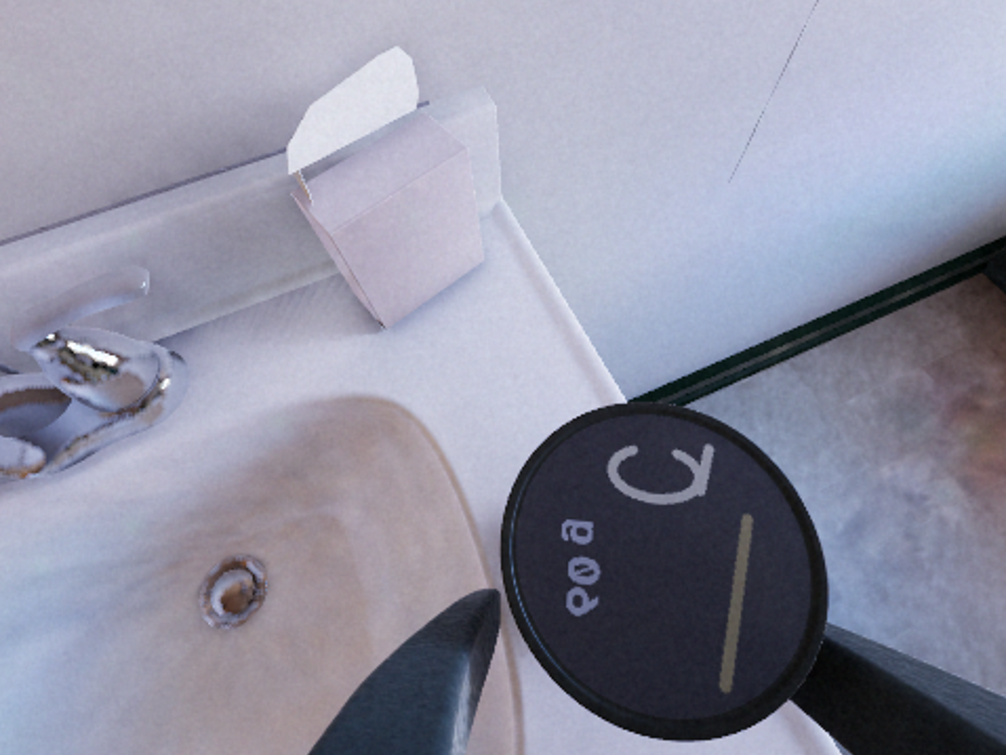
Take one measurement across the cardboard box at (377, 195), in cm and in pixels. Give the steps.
Real size ≈ 8.5 cm
Opposite edges: (318, 233), (460, 142)
Size in pixels = √((460 − 318)² + (233 − 142)²) = 169 px
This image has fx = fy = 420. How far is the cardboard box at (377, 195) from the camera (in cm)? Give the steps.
Distance from the camera = focal length × real size ÷ size in pixels = 420 × 8.5 ÷ 169 = 21.1 cm
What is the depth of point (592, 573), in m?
0.100
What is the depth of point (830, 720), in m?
0.104
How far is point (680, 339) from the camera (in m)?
0.780
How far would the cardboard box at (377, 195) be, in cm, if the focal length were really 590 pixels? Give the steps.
Distance from the camera = focal length × real size ÷ size in pixels = 590 × 8.5 ÷ 169 = 29.7 cm
